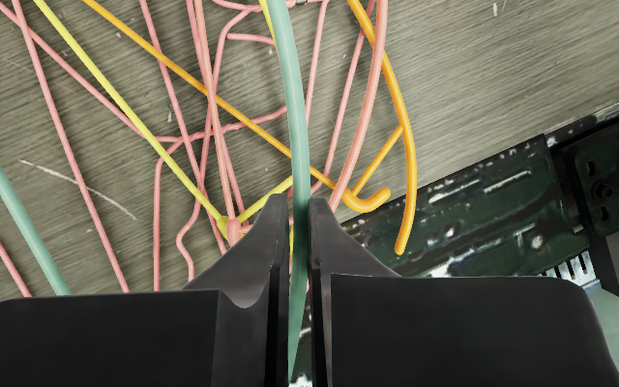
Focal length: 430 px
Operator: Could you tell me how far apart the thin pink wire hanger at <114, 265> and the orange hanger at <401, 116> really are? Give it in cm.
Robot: 20.7
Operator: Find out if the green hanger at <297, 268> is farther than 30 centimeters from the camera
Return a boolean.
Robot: False
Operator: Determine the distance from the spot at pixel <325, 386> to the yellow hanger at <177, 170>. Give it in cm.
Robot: 20.9
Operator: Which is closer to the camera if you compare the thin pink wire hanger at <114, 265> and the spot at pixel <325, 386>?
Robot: spot at pixel <325, 386>
